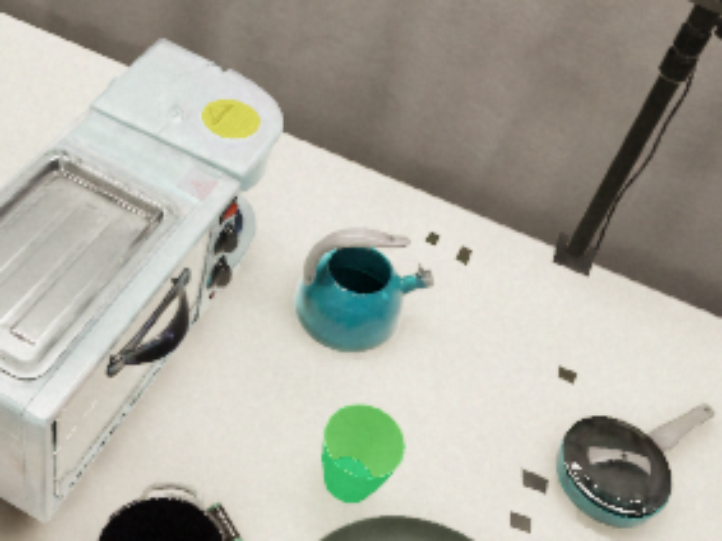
### What's the depth to the spot at (14,144)?
117.6 centimeters

### Distance of the spot at (253,276) relative to the spot at (213,350)?
11.5 centimeters

### Tell me how far into the scene the spot at (299,386) sits, measured from the camera.
104.3 centimeters

### Camera-to-metal tray at pixel (52,256) range?
83.7 centimeters

### So how far away from us is the spot at (503,8) in this picture?
148.7 centimeters

### How far does the spot at (253,276) lie from the point of view of this shot?
112.3 centimeters

### I'm wondering how far the metal tray at pixel (52,256) is from the cookware at pixel (608,452).
58.1 centimeters

### Distance from camera to the spot at (213,350): does it exceed 70 centimeters?
Yes

